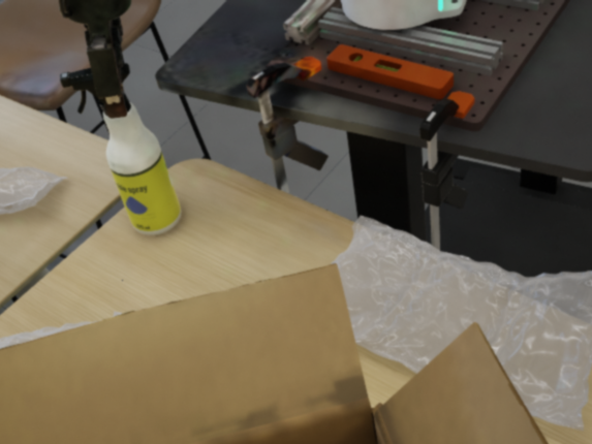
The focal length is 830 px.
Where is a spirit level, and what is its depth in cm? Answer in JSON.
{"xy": [372, 69], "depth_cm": 103.6}
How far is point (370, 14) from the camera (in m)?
1.067
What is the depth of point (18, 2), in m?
2.139
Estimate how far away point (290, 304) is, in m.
0.578
